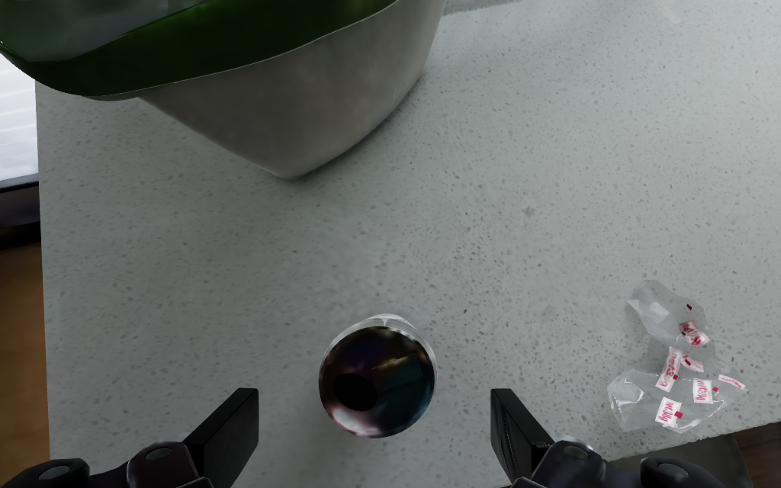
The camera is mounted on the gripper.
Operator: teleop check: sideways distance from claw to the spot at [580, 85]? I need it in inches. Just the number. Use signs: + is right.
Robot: 7.9
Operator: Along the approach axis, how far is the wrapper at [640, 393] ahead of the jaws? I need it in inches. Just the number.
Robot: 5.4
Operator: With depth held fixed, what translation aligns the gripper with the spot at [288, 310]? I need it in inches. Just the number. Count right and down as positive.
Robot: (-3.4, 0.0)
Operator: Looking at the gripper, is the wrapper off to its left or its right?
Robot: right
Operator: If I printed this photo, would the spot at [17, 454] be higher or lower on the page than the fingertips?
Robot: lower
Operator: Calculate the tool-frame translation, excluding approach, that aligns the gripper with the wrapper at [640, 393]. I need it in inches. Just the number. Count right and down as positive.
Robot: (8.2, 2.3)
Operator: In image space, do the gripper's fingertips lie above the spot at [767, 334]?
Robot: no
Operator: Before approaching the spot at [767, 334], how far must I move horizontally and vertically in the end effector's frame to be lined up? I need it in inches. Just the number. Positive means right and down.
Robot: (13.6, 0.8)
